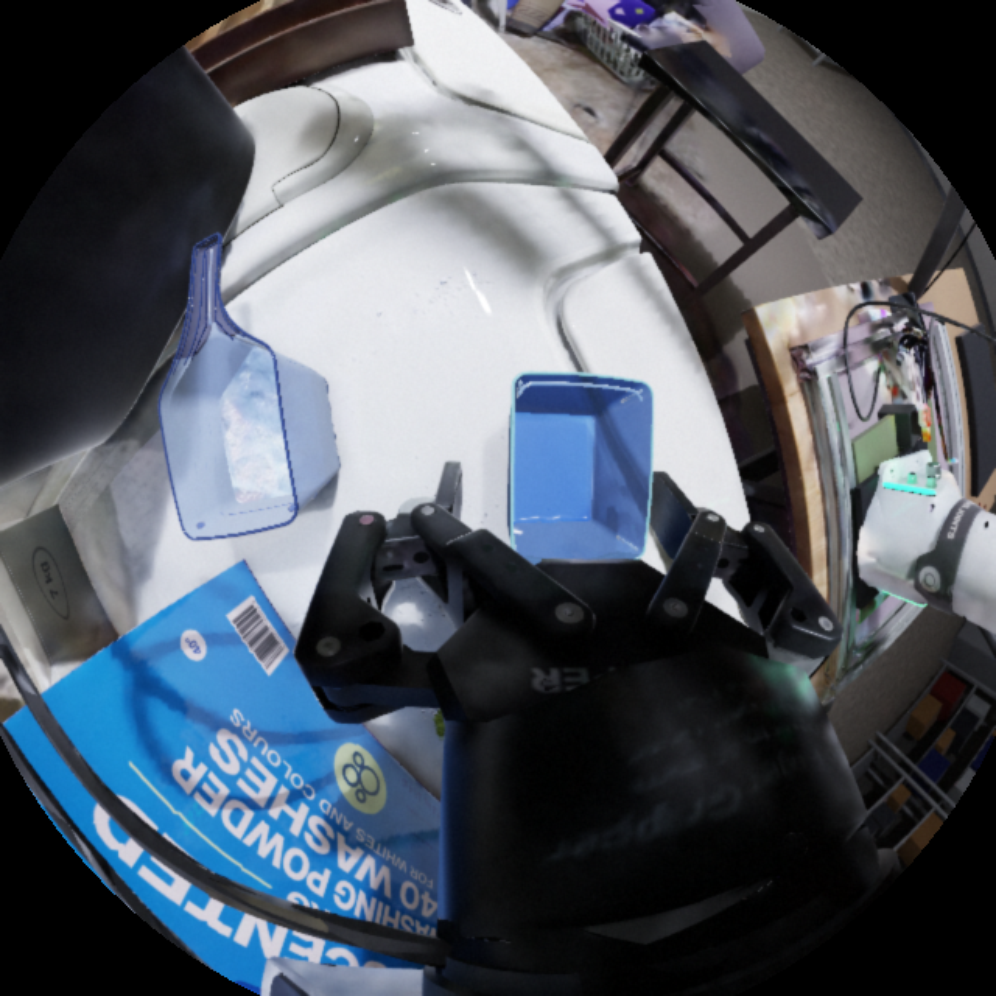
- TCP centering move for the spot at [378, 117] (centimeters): left 9.7 and up 20.4
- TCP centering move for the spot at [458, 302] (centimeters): left 4.6 and up 7.4
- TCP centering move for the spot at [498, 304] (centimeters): left 2.5 and up 7.2
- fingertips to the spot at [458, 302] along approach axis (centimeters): 4.7
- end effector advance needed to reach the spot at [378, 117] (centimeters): 8.2
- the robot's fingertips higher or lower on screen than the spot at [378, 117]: lower
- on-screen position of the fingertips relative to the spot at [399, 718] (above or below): above
